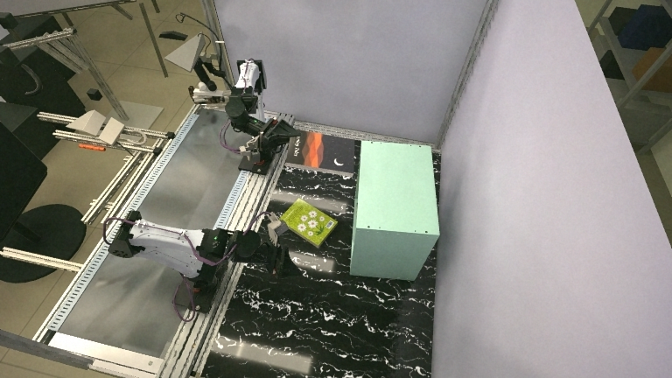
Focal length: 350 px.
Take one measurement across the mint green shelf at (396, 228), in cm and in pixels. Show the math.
Physical span: about 48.4 cm
Edge pixels: (392, 278), (403, 143)
Apparent span = sqrt((403 - 392)^2 + (278 - 143)^2) = 135 px
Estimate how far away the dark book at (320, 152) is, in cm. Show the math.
Physical span: about 20.9 cm
Edge pixels: (288, 147), (354, 158)
Apparent span = sqrt((354 - 288)^2 + (158 - 147)^2) = 67 px
Depth = focal length * physical span / apparent span = 350 * 20.9 / 67 = 109.2 cm
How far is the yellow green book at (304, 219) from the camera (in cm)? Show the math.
Physical span: about 20.1 cm
Edge pixels: (288, 208), (328, 235)
Apparent span = sqrt((328 - 288)^2 + (235 - 208)^2) = 48 px
Depth = focal length * physical span / apparent span = 350 * 20.1 / 48 = 146.6 cm
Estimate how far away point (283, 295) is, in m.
1.229
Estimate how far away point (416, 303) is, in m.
1.222
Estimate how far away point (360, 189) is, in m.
1.072
